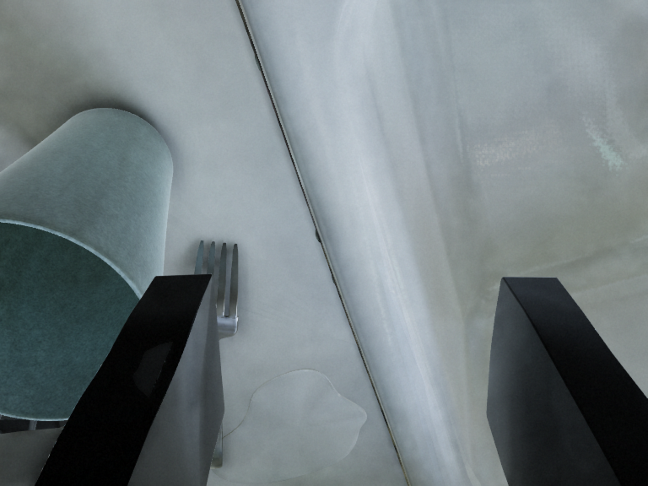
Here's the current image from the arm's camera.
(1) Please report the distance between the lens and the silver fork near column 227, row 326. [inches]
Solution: The depth of the silver fork near column 227, row 326 is 14 in.
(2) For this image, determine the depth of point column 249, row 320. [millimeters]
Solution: Relative to the camera, point column 249, row 320 sits at a depth of 384 mm.
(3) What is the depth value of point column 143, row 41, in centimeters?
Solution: Point column 143, row 41 is at a depth of 29 cm.
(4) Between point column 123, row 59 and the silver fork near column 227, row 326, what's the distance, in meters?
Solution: The vector from point column 123, row 59 to the silver fork near column 227, row 326 has a length of 0.15 m.
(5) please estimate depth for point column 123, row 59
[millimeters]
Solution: Point column 123, row 59 appears at a camera distance of 297 mm.
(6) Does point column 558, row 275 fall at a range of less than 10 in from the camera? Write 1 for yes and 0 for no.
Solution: 0
